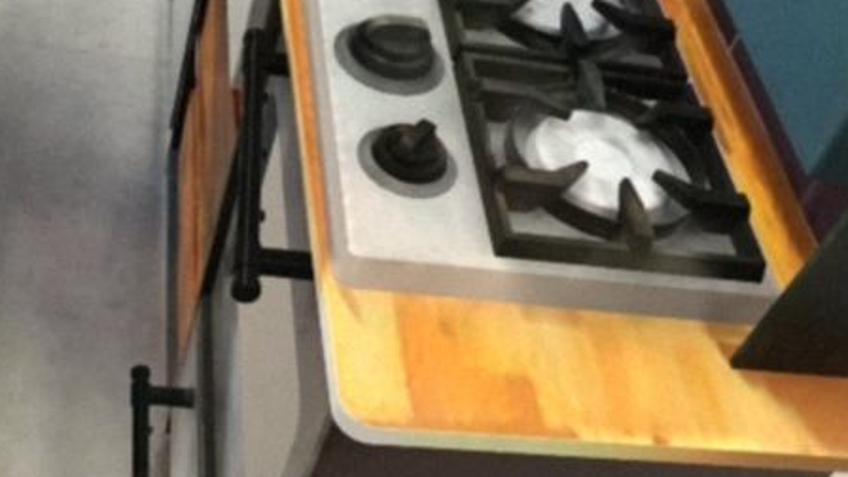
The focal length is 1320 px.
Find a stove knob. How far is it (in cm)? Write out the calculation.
Position in the image: (370, 44)
Edge pixels: (350, 47), (432, 47)
Apparent size = 432 − 350 = 82 px
True size ≈ 4.5 cm
Distance = focal length × true size ÷ apparent size = 1320 × 4.5 ÷ 82 = 72.4 cm
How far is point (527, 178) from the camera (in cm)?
62.6
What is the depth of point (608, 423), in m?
0.577
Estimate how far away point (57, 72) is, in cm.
151.3
